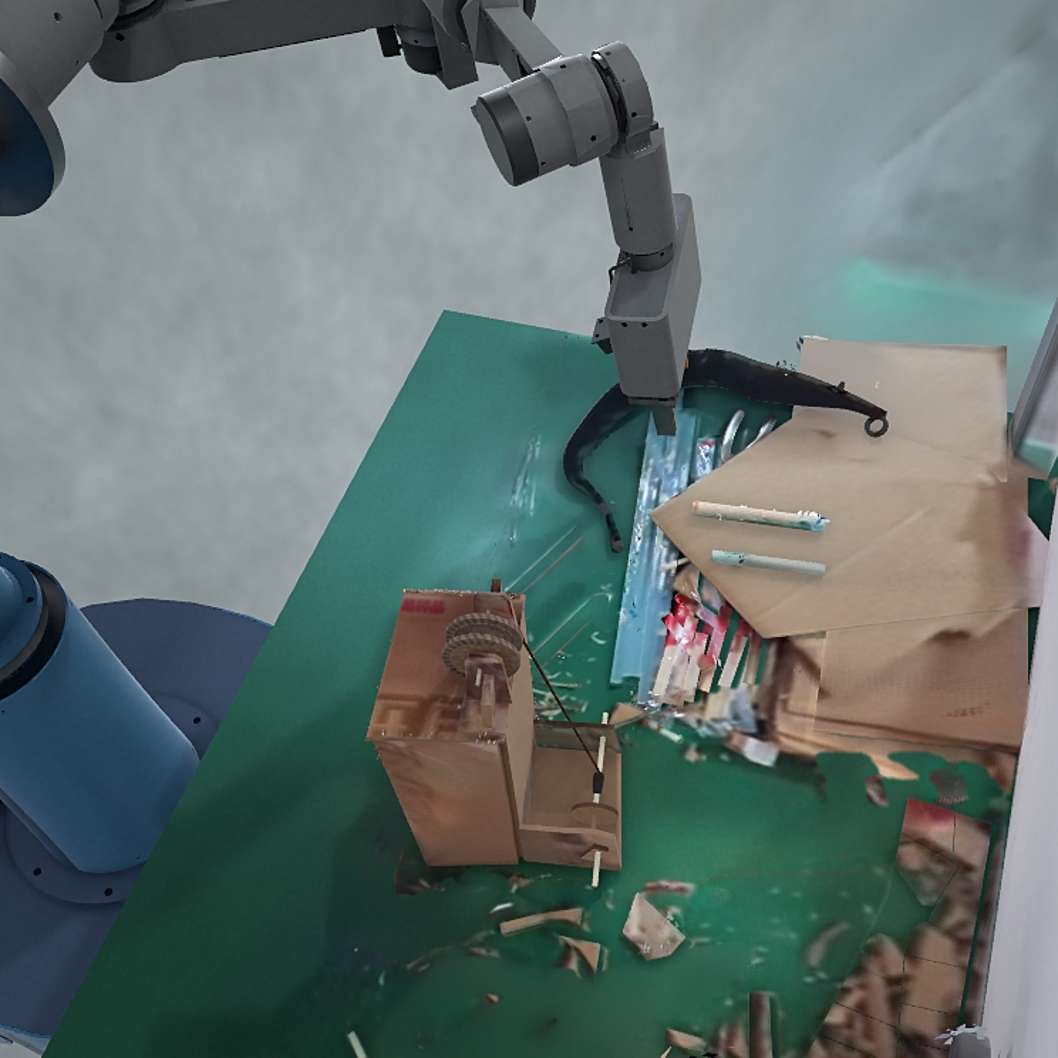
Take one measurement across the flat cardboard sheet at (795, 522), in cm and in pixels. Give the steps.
Real size ≈ 31.0 cm
Endpoints: (667, 537), (1012, 497)
Size in the image = √((1012 − 667)² + (537 − 497)²) = 347 px
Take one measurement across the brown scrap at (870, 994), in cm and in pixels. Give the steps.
Real size ≈ 4.0 cm
Endpoints: (843, 983), (899, 1007)
Size in the image = √((899 − 843)² + (1007 − 983)²) = 61 px
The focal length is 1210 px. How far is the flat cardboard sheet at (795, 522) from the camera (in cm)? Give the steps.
Depth = focal length × real size / size in the image = 1210 × 31.0 / 347 = 108.1 cm
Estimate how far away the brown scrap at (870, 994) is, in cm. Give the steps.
Depth = focal length × real size / size in the image = 1210 × 4.0 / 61 = 79.3 cm
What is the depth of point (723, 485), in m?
1.087
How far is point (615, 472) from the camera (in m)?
1.110
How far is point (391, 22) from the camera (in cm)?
99.2
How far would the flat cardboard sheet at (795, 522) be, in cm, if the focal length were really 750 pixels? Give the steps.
Depth = focal length × real size / size in the image = 750 × 31.0 / 347 = 67.0 cm
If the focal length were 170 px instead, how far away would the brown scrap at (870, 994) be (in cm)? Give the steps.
Depth = focal length × real size / size in the image = 170 × 4.0 / 61 = 11.1 cm
